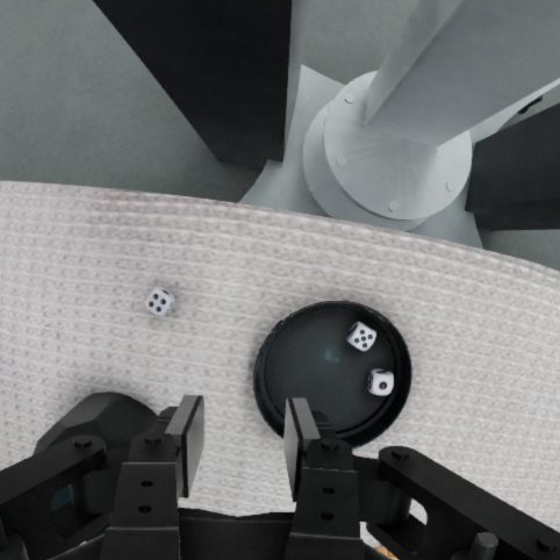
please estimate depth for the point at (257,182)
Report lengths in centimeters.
75.7

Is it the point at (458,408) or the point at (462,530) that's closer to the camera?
point at (462,530)

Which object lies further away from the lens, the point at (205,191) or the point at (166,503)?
point at (205,191)

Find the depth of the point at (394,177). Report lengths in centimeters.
60.0

